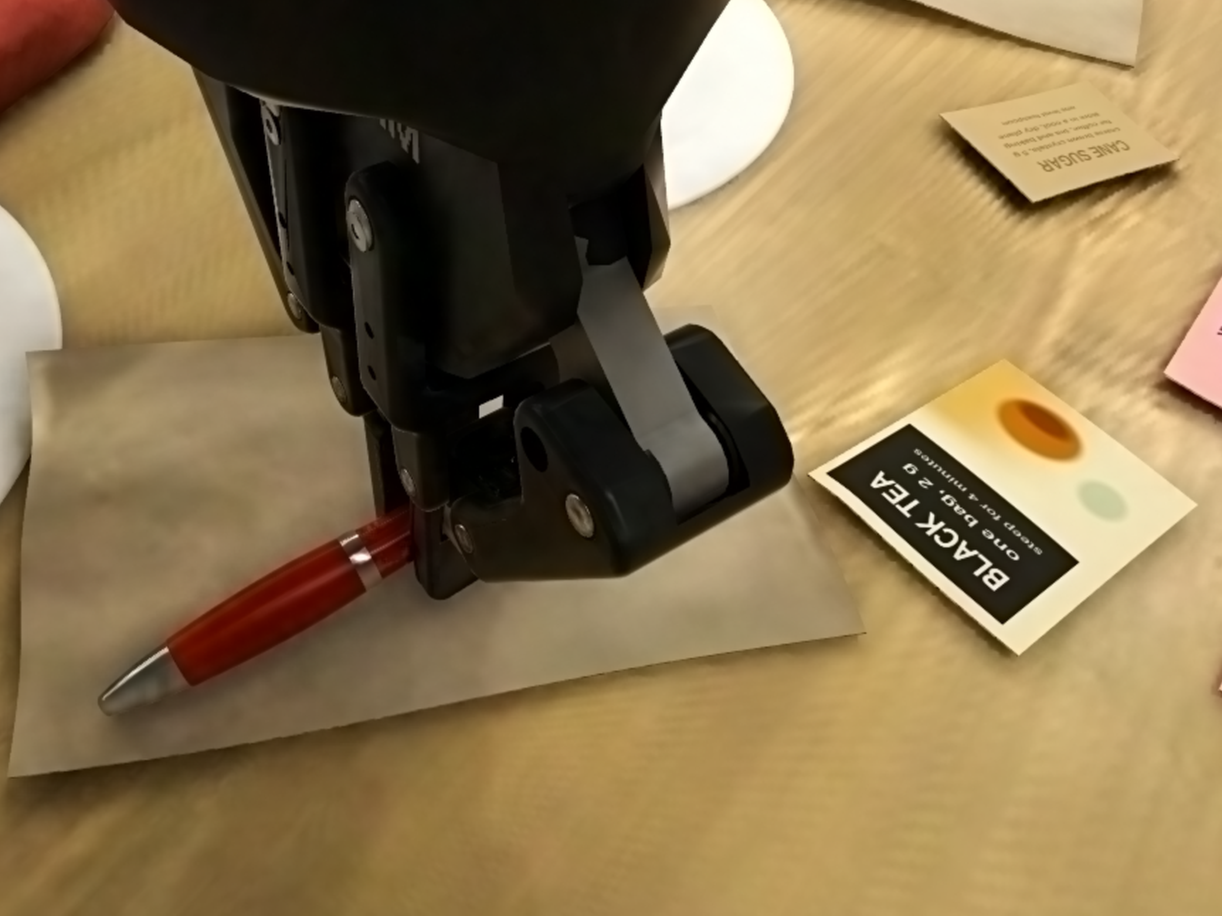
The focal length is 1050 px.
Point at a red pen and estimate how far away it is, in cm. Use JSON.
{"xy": [250, 626], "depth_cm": 19.6}
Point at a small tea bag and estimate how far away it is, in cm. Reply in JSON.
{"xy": [1066, 492], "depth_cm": 24.0}
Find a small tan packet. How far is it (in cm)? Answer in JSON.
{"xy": [1072, 124], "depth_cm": 32.7}
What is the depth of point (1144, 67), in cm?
35.9
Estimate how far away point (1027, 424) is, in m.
0.25
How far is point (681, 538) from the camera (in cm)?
12.0
